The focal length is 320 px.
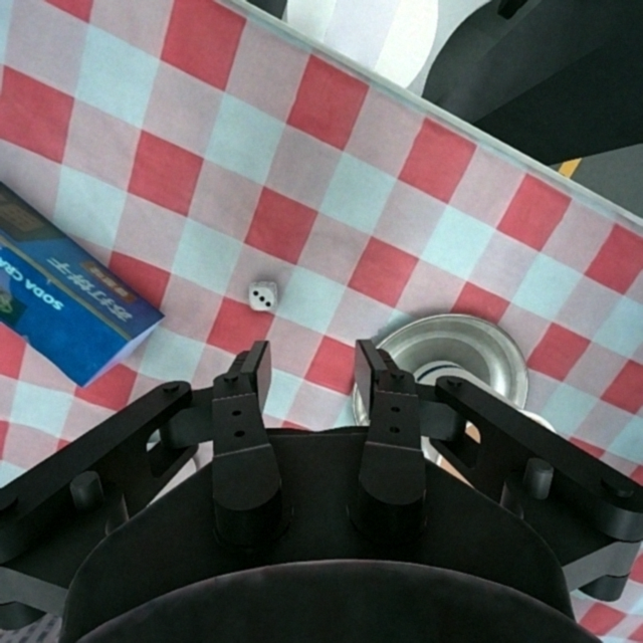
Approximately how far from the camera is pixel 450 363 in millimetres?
249

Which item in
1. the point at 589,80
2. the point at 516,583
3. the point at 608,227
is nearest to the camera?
the point at 516,583

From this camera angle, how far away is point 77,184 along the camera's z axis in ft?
0.69

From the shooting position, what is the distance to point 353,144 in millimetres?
208

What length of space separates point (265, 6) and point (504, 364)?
25.73 inches

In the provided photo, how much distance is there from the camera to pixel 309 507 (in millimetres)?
63

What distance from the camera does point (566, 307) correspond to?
24.9 centimetres

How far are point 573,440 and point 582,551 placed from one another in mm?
292

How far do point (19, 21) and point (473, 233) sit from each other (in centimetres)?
30.5

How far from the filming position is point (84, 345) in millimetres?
189

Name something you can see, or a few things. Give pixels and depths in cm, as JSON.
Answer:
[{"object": "white die", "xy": [267, 291], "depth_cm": 21.6}, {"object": "blue cracker box", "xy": [87, 329], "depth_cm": 18.7}]

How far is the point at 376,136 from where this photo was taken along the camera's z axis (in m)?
0.21

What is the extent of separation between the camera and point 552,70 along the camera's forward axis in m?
0.32

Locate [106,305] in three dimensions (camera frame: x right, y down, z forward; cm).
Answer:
(-13.1, -0.9, 19.5)

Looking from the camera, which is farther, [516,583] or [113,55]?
[113,55]

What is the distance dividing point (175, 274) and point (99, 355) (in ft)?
0.23

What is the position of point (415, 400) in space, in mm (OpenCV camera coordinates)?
(26, 22, 89)

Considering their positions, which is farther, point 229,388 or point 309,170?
point 309,170
